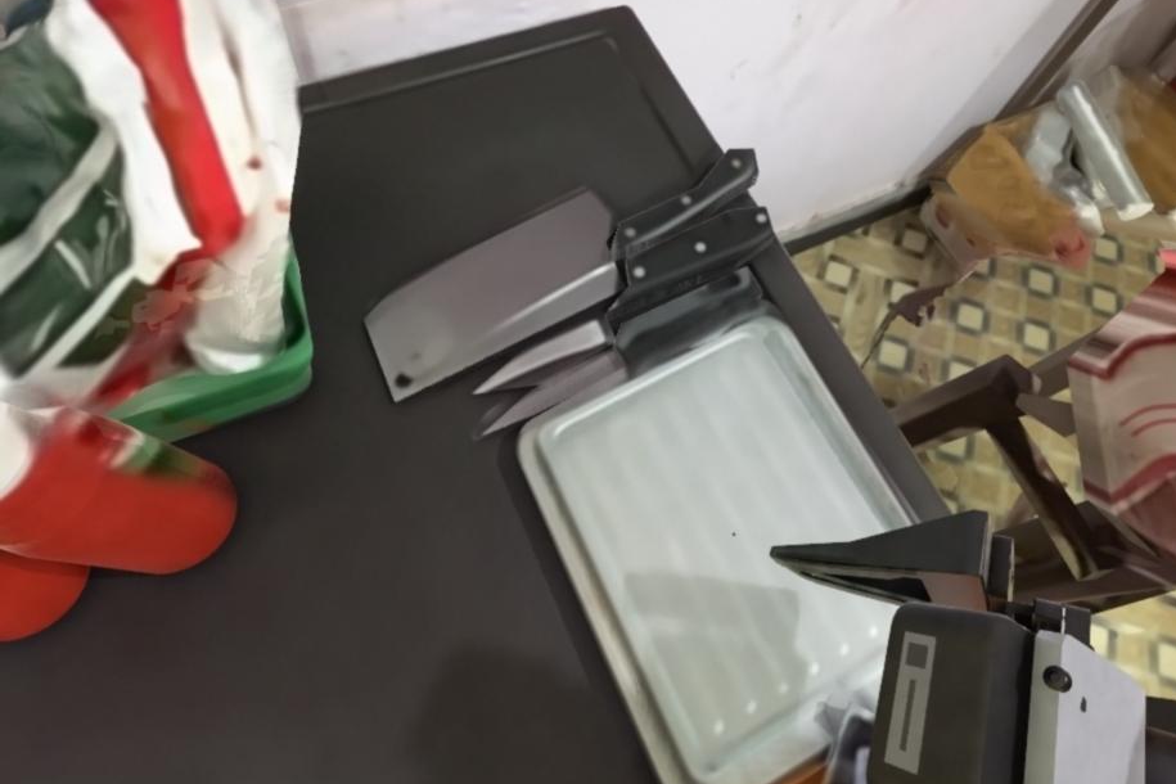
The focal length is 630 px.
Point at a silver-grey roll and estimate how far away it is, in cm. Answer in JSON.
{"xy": [1113, 162], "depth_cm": 95.1}
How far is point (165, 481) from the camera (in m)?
0.256
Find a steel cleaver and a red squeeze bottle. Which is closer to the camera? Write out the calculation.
Steel cleaver: pixel (473, 284), depth ~ 36.6 cm
Red squeeze bottle: pixel (112, 480), depth ~ 23.0 cm
Comparison: 23.0 < 36.6
Closer: red squeeze bottle
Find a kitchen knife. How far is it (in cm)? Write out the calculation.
Location: (650, 329)
Opposite edges: (518, 401), (754, 277)
Span in pixels = sqrt((754 - 518)**2 + (401 - 277)**2) = 267 px
Physical span ~ 15.3 cm
Distance from the camera = focal length * physical span / span in pixels = 630 * 15.3 / 267 = 36.1 cm
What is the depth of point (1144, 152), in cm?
102.3
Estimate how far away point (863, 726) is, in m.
0.281
